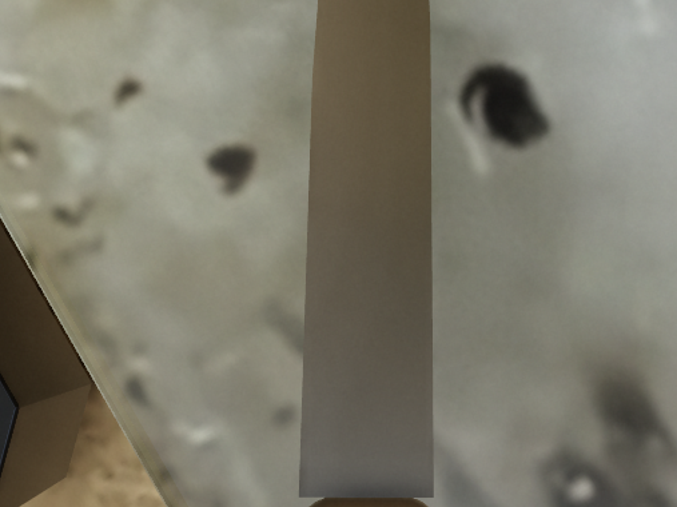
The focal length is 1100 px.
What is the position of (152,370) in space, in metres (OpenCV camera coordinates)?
(-0.033, 0.021, 0.199)

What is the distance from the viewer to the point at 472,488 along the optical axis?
19.7 centimetres

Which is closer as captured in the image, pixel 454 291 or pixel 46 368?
pixel 454 291

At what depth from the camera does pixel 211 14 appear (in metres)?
0.201

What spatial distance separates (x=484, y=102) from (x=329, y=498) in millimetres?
113

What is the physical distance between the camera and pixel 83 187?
0.659 feet

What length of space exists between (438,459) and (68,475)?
0.899 metres

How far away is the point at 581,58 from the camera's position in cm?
19.9

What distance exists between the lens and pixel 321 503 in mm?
101

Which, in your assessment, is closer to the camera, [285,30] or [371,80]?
[371,80]

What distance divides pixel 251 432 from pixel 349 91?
0.346 ft

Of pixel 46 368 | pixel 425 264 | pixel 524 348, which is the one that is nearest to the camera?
pixel 425 264

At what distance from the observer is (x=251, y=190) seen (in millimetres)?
200

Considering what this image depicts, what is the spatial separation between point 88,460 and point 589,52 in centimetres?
91.3

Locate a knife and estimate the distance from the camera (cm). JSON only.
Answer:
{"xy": [373, 504], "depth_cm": 10.0}

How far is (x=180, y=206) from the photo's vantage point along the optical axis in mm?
200

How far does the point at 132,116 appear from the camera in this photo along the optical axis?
20.1 cm

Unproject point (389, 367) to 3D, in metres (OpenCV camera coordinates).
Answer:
(0.005, 0.011, 0.103)
